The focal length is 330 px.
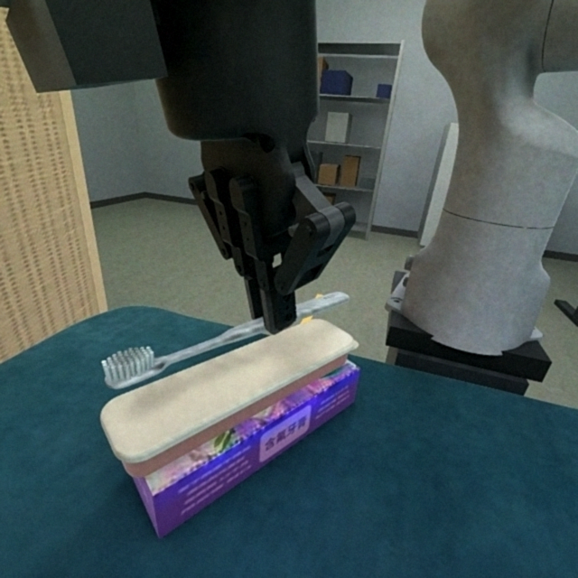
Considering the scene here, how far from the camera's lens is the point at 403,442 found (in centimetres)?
27.5

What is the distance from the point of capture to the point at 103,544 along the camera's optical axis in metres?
0.192

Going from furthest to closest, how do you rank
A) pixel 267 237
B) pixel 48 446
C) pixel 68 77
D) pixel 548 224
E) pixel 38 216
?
pixel 38 216 > pixel 548 224 > pixel 48 446 > pixel 267 237 > pixel 68 77

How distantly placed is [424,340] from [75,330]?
16.03 inches

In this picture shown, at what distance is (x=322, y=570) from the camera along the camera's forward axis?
0.619 feet

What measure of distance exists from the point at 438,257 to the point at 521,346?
0.457ft

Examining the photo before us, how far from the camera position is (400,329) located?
394 millimetres

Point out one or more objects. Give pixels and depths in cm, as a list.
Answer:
- white toothbrush [120,366]: 16.6 cm

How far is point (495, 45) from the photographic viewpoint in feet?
0.967

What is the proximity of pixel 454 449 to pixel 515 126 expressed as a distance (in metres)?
0.288

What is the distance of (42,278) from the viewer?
0.799 meters

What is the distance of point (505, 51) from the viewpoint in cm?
29.3

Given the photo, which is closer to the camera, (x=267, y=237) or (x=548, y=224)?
(x=267, y=237)

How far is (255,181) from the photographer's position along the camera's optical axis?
0.160 m

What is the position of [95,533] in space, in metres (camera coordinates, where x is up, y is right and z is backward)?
(-0.145, -0.115, -0.196)

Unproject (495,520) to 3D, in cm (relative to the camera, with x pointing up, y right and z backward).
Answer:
(-15.6, 13.9, -22.2)

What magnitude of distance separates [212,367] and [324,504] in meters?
0.120

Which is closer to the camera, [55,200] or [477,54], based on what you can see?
[477,54]
